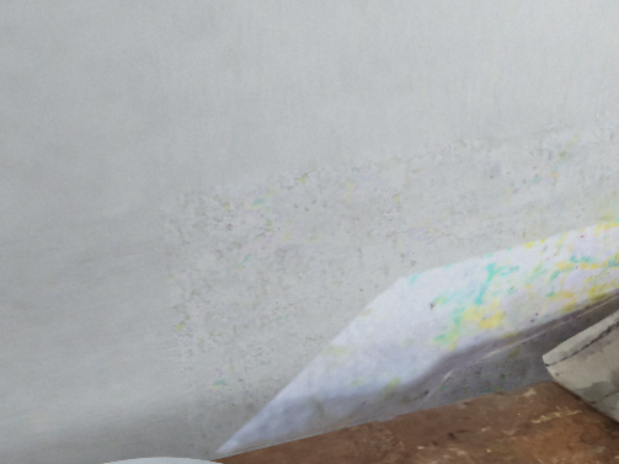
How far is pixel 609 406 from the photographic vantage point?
0.95 meters

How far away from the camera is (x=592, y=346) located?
1.00 meters

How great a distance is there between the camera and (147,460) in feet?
2.84

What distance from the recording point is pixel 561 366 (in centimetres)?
98.1

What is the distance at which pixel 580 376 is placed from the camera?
97.4cm
